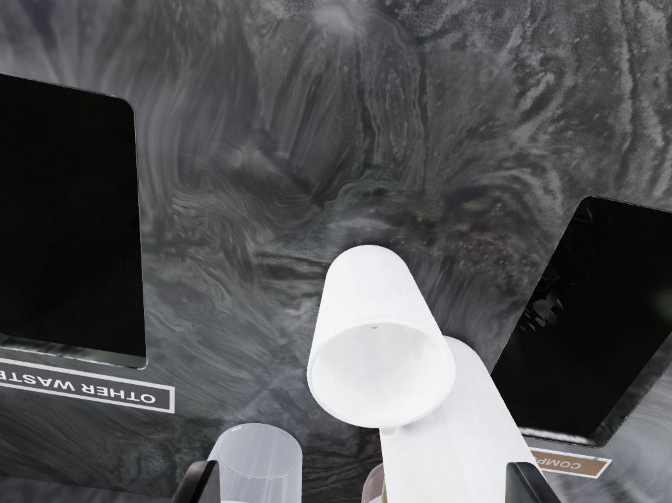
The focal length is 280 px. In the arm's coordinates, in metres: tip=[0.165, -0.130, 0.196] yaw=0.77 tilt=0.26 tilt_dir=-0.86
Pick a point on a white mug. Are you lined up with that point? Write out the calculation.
White mug: at (392, 344)
Where the gripper would land: (351, 271)
Gap right in the picture ~ 0.028 m
Gap up in the picture ~ -0.037 m
Picture right, in the arm's axes = (cos(yaw), sin(yaw)) = (cos(0.77), sin(0.77)) = (0.718, 0.696)
Picture up, in the arm's axes = (-sin(yaw), cos(yaw)) = (-0.696, 0.718)
Move = gap right * picture right + gap up * picture up = 0.028 * (0.718, 0.696) + (-0.037) * (-0.696, 0.718) = (0.046, -0.007) m
Goal = tip + move = (0.165, -0.130) + (0.046, -0.007) = (0.211, -0.137) m
Length of the move = sqrt(0.046**2 + (-0.007)**2) = 0.047 m
Lined up (within 0.02 m)? 0.047 >= 0.02, so no
